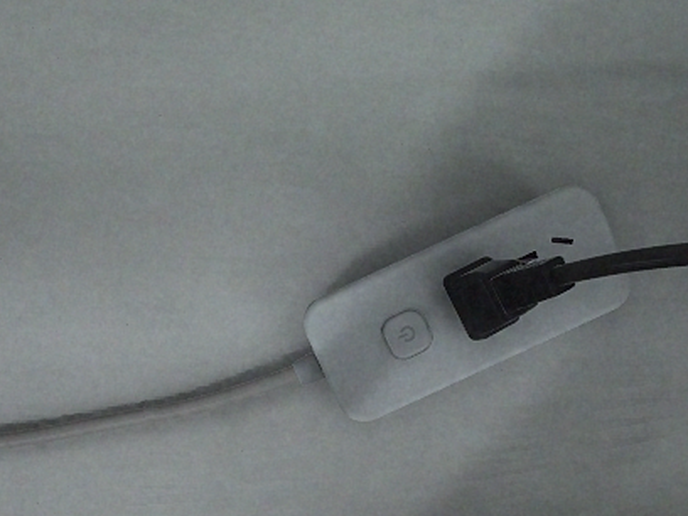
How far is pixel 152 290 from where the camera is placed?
20.8cm

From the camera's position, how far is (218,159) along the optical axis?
214 millimetres

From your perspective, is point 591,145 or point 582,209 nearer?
point 582,209

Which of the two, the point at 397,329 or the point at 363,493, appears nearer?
the point at 397,329

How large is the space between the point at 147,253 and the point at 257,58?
92 mm

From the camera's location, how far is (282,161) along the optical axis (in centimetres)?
21.7

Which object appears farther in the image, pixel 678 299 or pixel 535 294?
pixel 678 299

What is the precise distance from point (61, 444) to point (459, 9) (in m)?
0.24

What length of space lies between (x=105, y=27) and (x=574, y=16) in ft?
0.63

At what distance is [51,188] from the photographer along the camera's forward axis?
8.11 inches

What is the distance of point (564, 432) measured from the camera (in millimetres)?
223

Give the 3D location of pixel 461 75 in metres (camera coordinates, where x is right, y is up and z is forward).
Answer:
(0.047, 0.074, 0.228)

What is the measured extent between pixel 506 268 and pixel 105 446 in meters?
0.17

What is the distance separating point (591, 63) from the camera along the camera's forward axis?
235 millimetres

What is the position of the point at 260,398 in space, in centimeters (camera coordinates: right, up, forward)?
(-3.6, -6.0, 21.0)

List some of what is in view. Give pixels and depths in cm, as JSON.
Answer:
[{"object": "black power plug", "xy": [498, 284], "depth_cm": 16.5}]

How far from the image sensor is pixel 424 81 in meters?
0.23

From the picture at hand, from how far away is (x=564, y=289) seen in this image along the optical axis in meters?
0.15
